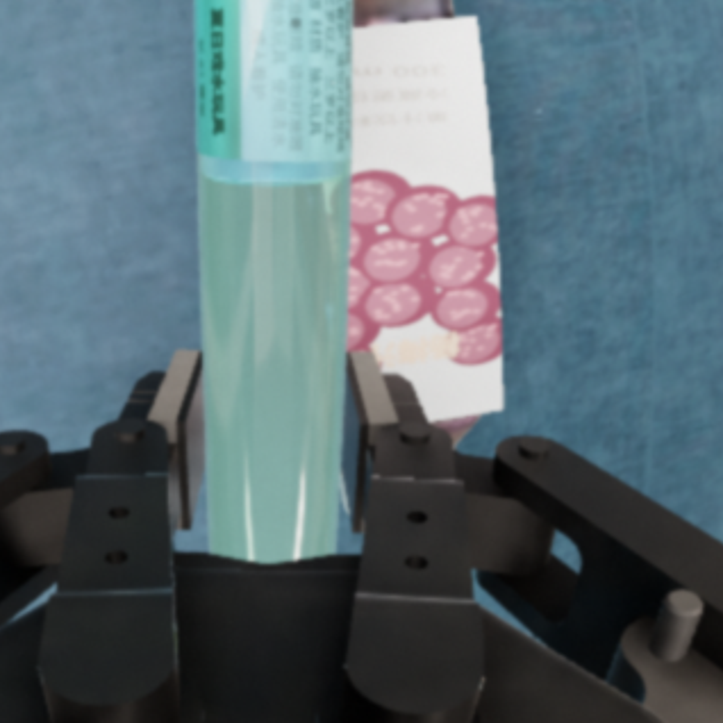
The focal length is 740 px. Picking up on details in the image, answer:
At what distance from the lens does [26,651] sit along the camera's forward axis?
0.221 ft

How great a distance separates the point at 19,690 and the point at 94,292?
7.47 inches

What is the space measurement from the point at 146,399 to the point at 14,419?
142mm

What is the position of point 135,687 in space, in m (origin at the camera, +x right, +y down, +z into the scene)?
(-0.018, 0.027, 0.055)

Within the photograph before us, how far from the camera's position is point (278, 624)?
7.7 centimetres

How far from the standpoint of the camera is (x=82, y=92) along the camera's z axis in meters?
0.209

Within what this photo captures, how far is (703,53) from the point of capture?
0.225 metres

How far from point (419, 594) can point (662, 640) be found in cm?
3.2

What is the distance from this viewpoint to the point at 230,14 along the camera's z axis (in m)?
0.110

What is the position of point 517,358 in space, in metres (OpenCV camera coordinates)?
(0.055, -0.001, 0.259)

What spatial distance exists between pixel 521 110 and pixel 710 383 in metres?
0.133

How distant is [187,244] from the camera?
0.232m

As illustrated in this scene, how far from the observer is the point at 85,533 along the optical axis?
79mm

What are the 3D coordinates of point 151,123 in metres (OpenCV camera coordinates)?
(-0.065, -0.074, 0.216)

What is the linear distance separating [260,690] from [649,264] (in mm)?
225

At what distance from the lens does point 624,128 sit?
23.2cm

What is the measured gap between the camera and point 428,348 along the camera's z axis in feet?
0.668
